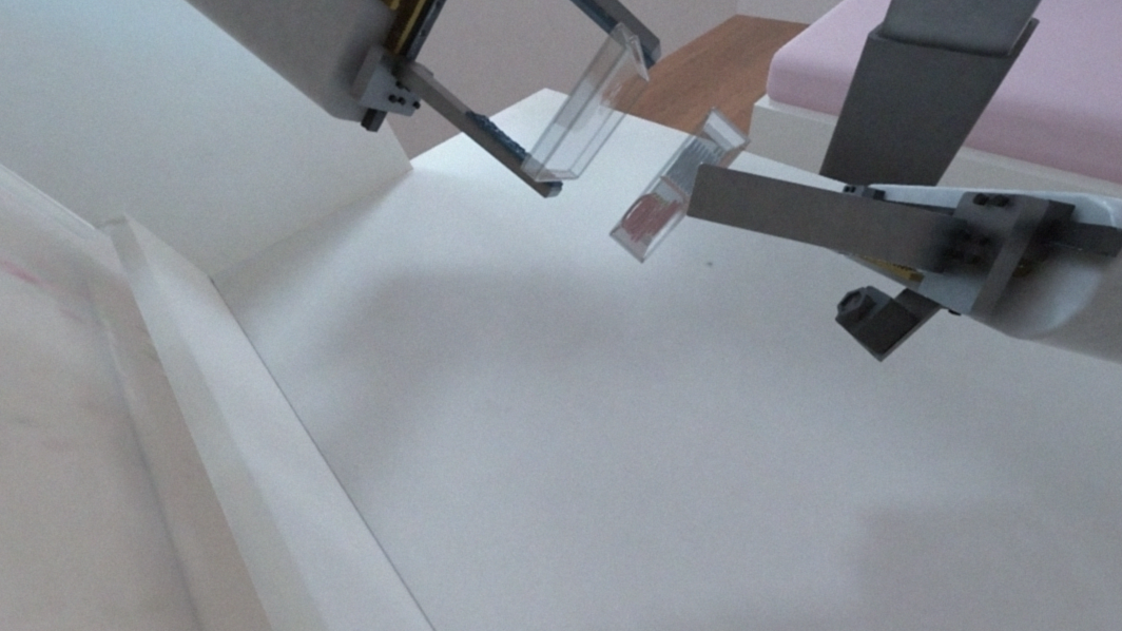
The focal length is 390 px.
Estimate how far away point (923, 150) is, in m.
0.473
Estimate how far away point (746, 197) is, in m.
0.141
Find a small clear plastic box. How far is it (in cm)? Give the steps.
Position in the image: (672, 189)
Opposite edges: (623, 248), (732, 122)
Span in pixels = sqrt((732 - 623)^2 + (248 - 122)^2) = 167 px
True span: about 6.2 cm
Depth = focal length * true span / span in pixels = 390 * 6.2 / 167 = 14.5 cm
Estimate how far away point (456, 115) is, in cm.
18.4
